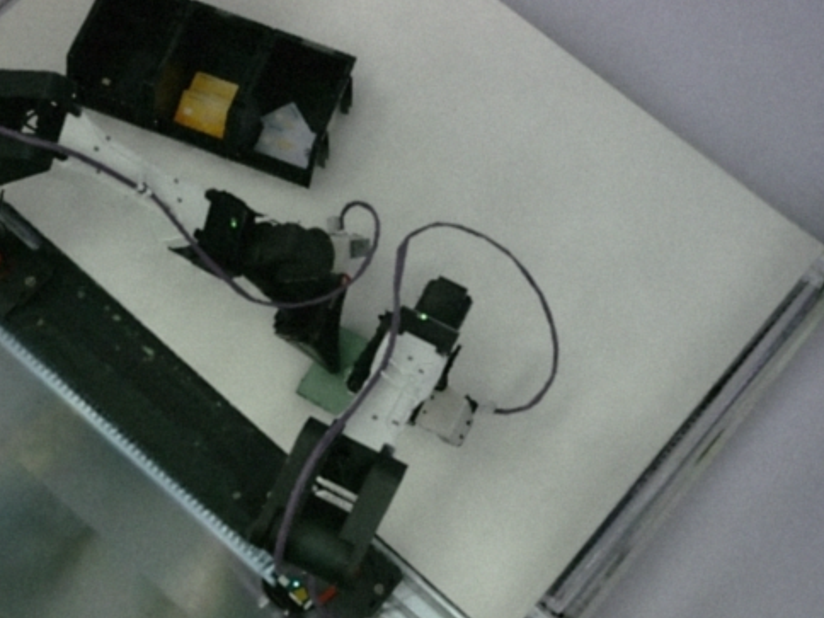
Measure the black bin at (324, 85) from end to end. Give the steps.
Real span ≈ 18.8 cm
Edges: (269, 175), (317, 42)
Span in pixels = √((317 − 269)² + (175 − 42)²) = 141 px
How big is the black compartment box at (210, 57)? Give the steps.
Real span ≈ 18.8 cm
Edges: (180, 142), (228, 11)
Span in pixels = √((228 − 180)² + (142 − 11)²) = 140 px
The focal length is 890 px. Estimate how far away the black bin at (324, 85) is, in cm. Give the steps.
Depth = focal length × real span ÷ span in pixels = 890 × 18.8 ÷ 141 = 118.7 cm
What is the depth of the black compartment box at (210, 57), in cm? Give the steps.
Depth = focal length × real span ÷ span in pixels = 890 × 18.8 ÷ 140 = 119.5 cm
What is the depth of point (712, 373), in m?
1.19
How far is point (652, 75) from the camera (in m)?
1.25
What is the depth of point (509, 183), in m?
1.25
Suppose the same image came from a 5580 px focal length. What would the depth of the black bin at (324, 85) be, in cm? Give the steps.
Depth = focal length × real span ÷ span in pixels = 5580 × 18.8 ÷ 141 = 744.0 cm
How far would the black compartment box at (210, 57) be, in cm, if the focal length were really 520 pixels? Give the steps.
Depth = focal length × real span ÷ span in pixels = 520 × 18.8 ÷ 140 = 69.8 cm
